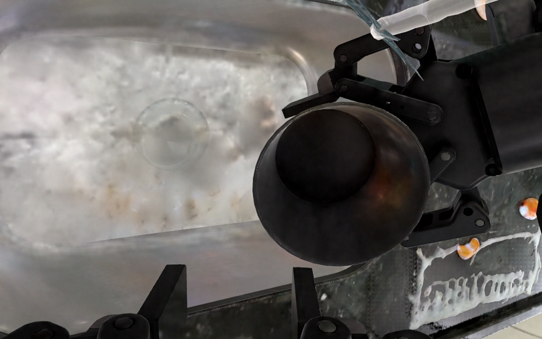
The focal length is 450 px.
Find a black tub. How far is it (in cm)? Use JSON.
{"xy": [371, 162], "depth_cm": 32.5}
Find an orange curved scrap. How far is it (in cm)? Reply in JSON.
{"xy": [468, 251], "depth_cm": 61.3}
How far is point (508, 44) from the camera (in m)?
0.251
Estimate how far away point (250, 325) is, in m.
0.446
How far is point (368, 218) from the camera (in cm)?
29.5
